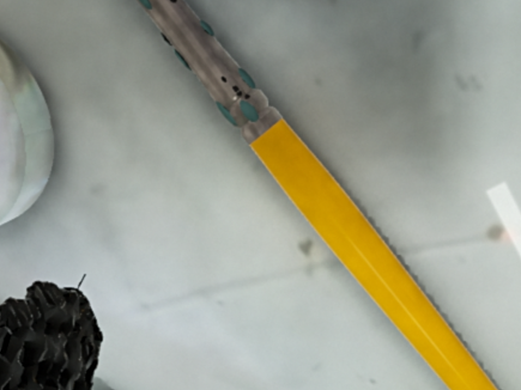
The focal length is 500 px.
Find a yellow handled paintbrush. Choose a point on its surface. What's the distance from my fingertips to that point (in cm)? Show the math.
Where the fingertips would meet: pixel (315, 317), depth ≈ 8.9 cm
Yellow handled paintbrush: pixel (238, 97), depth ≈ 13.2 cm
Ahead = object depth - fingertip depth = 13.2 - 8.9 = 4.3 cm
Right of the fingertips ≈ -2.1 cm
Down from the fingertips ≈ -5.0 cm
Distance = sqrt(ahead^2 + right^2 + down^2) = sqrt(4.3^2 + (-2.1)^2 + (-5.0)^2) = 6.9 cm
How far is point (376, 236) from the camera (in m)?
0.145
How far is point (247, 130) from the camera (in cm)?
13.4
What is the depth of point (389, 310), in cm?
14.9
